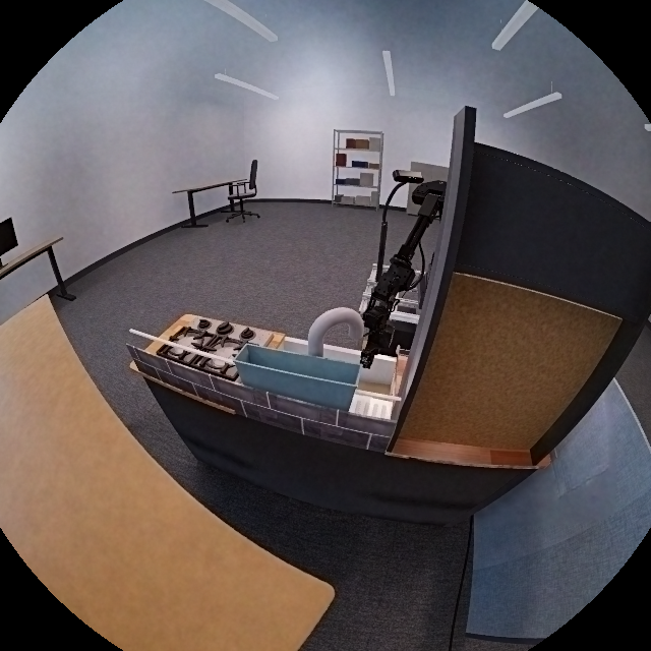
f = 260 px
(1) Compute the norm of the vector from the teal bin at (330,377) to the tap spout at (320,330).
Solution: My estimate is 89 mm.
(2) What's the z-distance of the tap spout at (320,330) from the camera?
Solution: Somewhere near 420 mm.
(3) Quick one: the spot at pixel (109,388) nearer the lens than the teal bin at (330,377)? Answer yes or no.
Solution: no
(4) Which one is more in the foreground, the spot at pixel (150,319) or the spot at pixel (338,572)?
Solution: Going with the spot at pixel (338,572).
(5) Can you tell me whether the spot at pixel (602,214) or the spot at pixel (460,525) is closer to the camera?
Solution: The spot at pixel (602,214) is closest.
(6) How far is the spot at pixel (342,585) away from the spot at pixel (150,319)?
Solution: About 2018 mm.
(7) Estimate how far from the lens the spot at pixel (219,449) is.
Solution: The camera is 712 mm from the spot at pixel (219,449).
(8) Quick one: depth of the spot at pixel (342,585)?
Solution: I'd say 536 mm.
